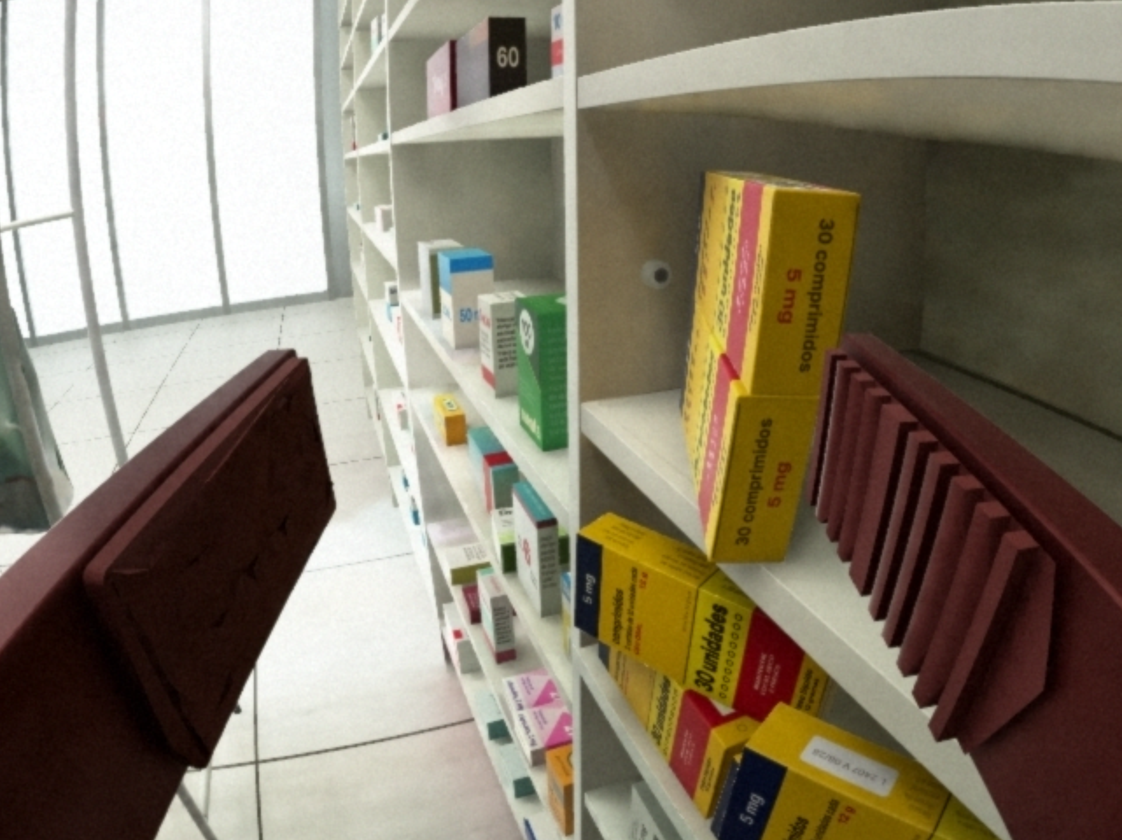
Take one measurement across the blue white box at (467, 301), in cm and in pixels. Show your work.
Physical span ≈ 9.2 cm
Edges: (464, 250), (470, 347)
Span in the image = √((470 - 464)² + (347 - 250)²) = 97 px
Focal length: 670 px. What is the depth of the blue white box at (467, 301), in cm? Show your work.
Distance = focal length × physical span / span in the image = 670 × 9.2 / 97 = 63.5 cm
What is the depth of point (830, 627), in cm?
15.6
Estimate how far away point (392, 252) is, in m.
0.974
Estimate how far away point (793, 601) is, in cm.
16.9
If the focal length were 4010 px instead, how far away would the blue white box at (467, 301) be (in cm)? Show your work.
Distance = focal length × physical span / span in the image = 4010 × 9.2 / 97 = 380.3 cm
